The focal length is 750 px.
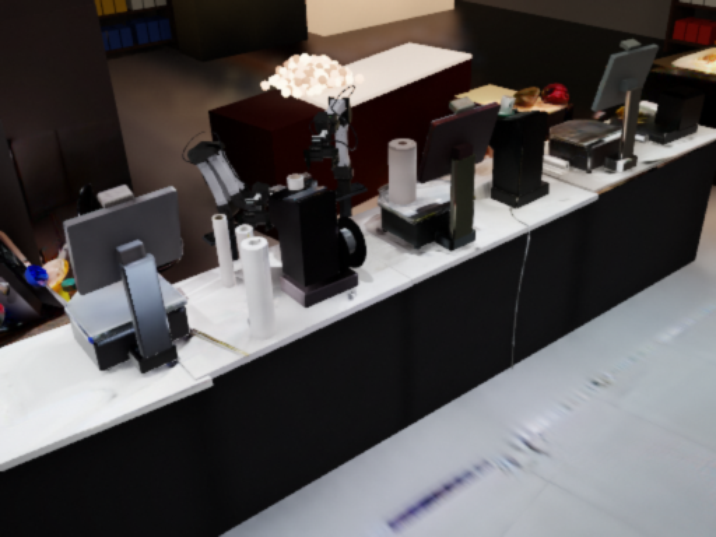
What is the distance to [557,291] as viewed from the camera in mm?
3696

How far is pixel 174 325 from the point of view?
257.6cm

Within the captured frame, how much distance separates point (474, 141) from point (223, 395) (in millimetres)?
1372

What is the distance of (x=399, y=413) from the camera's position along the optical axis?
3281 millimetres

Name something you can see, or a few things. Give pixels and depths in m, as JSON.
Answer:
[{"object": "thin rectangular panel", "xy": [105, 241], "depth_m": 2.239}, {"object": "thin white roll", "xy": [227, 273], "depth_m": 2.887}, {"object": "black packaging machine", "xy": [312, 238], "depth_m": 2.680}]

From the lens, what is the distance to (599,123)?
390.5cm

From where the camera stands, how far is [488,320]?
11.251ft

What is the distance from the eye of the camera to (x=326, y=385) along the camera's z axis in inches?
114.82

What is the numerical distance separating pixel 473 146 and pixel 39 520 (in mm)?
1997

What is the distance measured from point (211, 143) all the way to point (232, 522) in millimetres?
1494

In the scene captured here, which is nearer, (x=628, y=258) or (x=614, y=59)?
(x=614, y=59)

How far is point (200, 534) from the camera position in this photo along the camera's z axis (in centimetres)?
280.7

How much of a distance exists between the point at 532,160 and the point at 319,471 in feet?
5.39

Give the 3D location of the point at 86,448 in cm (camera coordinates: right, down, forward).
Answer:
(-84.6, 55.9, 233.9)

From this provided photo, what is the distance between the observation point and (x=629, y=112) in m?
3.56

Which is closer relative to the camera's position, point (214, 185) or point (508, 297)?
point (214, 185)

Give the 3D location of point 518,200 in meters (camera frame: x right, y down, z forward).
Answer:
(0.725, -0.307, 3.407)
